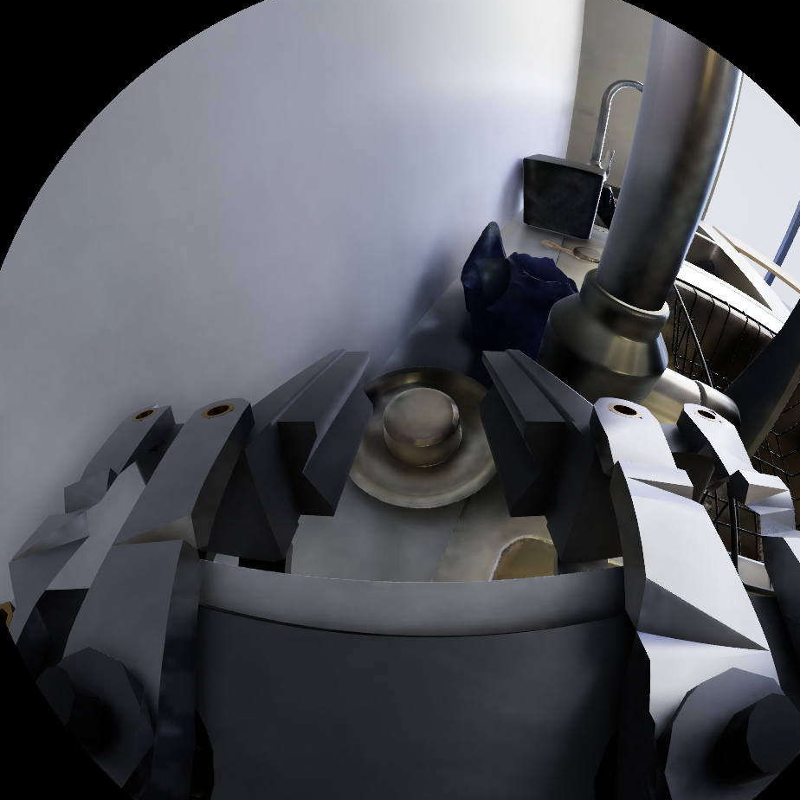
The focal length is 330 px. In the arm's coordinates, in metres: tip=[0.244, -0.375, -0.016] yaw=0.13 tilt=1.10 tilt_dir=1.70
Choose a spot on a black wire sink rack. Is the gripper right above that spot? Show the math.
Black wire sink rack: at (704, 370)
Going straight down, the gripper lands at: (427, 441)
Offset right in the image ≈ 0.214 m
Offset up in the image ≈ 0.075 m
Image right, in the arm's axes = (cos(yaw), sin(yaw)) = (cos(0.13), sin(0.13)) = (0.992, 0.130)
Image up, in the arm's axes = (-sin(yaw), cos(yaw)) = (-0.130, 0.992)
Move = offset right * image right + offset up * image up = 0.214 * (0.992, 0.130) + 0.075 * (-0.130, 0.992) = (0.203, 0.102) m
New position = tip + move = (0.244, -0.375) + (0.203, 0.102) = (0.447, -0.273) m
Distance to move = sqrt(0.203^2 + 0.102^2) = 0.227 m
Lined up (within 0.02 m)? 0.227 >= 0.02, so no
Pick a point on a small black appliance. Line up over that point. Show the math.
Small black appliance: at (583, 190)
Going straight down, the gripper lands at: (427, 441)
Offset right in the image ≈ 0.177 m
Offset up in the image ≈ 0.321 m
Image right, in the arm's axes = (cos(yaw), sin(yaw)) = (cos(0.13), sin(0.13)) = (0.992, 0.130)
Image up, in the arm's axes = (-sin(yaw), cos(yaw)) = (-0.130, 0.992)
Move = offset right * image right + offset up * image up = 0.177 * (0.992, 0.130) + 0.321 * (-0.130, 0.992) = (0.134, 0.341) m
New position = tip + move = (0.244, -0.375) + (0.134, 0.341) = (0.378, -0.034) m
Distance to move = sqrt(0.134^2 + 0.341^2) = 0.366 m
Lined up already (within 0.02 m)? 0.366 >= 0.02, so no
